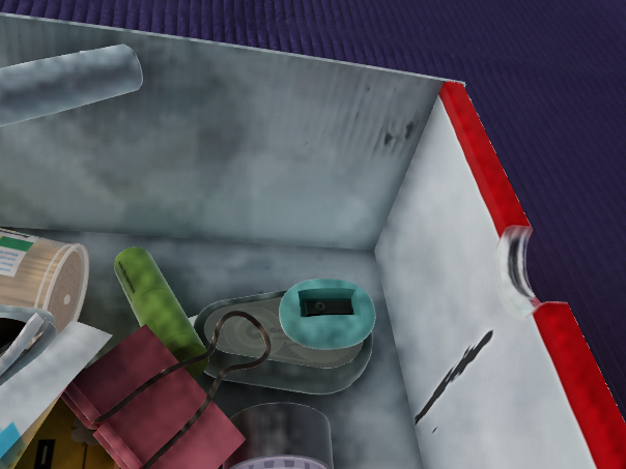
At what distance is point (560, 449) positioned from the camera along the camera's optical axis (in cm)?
15.8

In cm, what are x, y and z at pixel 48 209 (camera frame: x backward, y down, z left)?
(-27.4, -1.1, 12.0)

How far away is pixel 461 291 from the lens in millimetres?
218

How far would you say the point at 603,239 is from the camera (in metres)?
0.370

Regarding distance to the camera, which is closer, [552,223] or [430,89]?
[430,89]

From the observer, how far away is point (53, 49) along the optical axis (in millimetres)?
224

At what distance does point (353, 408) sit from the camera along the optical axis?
250mm

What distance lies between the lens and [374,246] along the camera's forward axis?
31.5 cm

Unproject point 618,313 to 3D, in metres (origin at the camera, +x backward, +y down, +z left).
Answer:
(-0.329, 0.043, -0.168)

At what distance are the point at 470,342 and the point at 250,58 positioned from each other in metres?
0.135

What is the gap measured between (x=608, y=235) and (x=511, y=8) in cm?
31.1

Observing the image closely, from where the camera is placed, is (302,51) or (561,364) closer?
(561,364)

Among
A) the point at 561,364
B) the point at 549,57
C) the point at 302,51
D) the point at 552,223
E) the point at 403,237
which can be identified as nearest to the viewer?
the point at 561,364

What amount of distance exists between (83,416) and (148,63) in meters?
0.131

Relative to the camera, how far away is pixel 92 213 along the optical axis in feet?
0.914

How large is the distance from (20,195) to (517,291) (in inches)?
8.35

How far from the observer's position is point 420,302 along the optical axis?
254 millimetres
